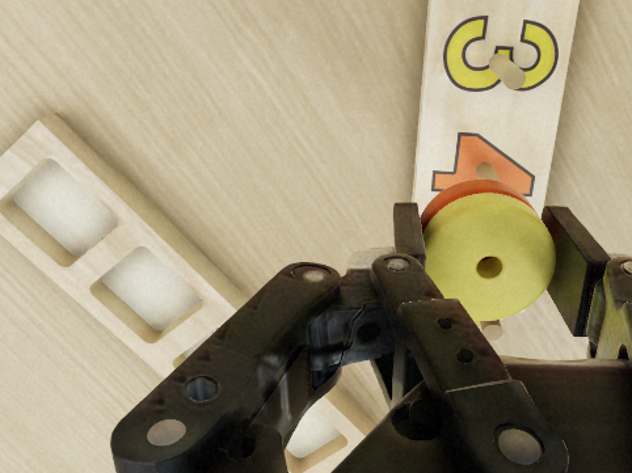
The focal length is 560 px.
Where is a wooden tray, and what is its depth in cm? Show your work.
Pixel: (118, 271)
Opposite edges: (63, 289), (149, 201)
Apparent size = √((149 - 63)² + (289 - 201)²) = 123 px
Real size ≈ 5.6 cm
Depth = focal length · real size / apparent size = 560 · 5.6 / 123 = 25.5 cm
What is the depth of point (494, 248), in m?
0.149
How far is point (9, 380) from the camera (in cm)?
28.6
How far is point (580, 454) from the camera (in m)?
0.078
